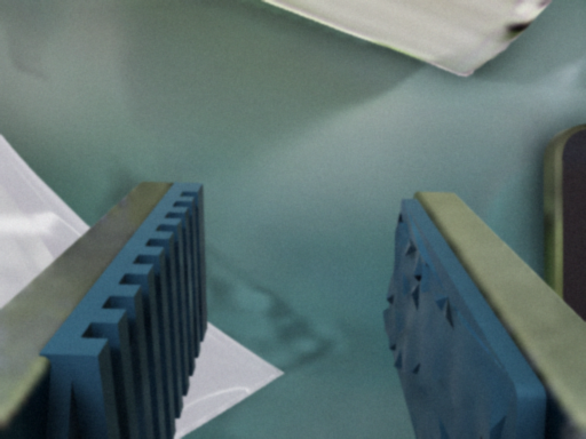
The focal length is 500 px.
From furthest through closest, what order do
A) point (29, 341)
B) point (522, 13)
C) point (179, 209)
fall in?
1. point (522, 13)
2. point (179, 209)
3. point (29, 341)

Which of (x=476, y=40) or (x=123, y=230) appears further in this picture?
(x=476, y=40)

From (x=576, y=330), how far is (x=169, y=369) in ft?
0.131

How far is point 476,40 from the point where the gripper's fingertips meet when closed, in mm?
116

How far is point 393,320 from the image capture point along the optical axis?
0.073 metres

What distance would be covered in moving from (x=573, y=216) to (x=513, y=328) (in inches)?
5.80

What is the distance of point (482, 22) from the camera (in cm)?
14.7

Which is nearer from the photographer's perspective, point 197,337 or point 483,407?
point 483,407

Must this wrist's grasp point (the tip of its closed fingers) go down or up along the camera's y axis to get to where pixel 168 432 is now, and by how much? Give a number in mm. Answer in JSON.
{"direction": "down", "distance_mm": 18}

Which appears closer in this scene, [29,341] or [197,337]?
[29,341]

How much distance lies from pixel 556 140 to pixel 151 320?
0.163 m

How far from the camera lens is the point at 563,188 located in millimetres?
166

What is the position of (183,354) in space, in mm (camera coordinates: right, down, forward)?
(-14, 17, 63)

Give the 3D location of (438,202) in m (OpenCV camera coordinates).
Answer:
(0.020, -0.002, 0.067)

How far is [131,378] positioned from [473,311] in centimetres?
2.9

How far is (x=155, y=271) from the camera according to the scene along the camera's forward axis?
0.163 ft

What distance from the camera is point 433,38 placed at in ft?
0.535

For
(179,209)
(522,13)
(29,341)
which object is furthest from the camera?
(522,13)

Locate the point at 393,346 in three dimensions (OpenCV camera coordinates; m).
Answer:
(0.014, 0.018, 0.071)

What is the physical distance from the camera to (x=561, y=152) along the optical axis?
0.166 metres

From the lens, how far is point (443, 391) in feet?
0.160

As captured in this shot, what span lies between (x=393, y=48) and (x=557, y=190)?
0.073m

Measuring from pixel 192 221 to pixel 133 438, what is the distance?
2.9cm

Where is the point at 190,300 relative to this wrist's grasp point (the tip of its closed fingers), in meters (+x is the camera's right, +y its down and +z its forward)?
(-0.014, 0.004, -0.010)

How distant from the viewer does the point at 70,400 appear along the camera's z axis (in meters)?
0.035

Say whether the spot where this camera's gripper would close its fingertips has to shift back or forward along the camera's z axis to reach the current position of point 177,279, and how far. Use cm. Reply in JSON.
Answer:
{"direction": "back", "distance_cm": 1.7}

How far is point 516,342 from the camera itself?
0.126ft
